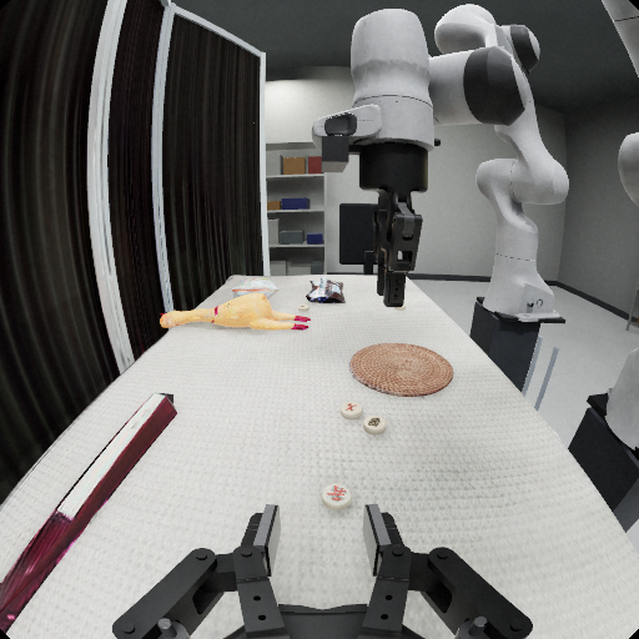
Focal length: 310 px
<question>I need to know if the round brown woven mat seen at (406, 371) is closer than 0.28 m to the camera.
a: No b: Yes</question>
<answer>a</answer>
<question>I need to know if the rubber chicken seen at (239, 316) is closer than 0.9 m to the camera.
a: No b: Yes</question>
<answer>b</answer>
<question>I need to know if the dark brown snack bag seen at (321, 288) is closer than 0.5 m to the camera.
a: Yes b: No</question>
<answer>b</answer>
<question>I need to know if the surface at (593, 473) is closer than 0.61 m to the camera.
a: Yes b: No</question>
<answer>a</answer>
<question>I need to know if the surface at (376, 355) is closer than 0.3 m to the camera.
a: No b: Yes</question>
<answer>a</answer>
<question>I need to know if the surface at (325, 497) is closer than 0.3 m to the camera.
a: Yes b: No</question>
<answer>a</answer>
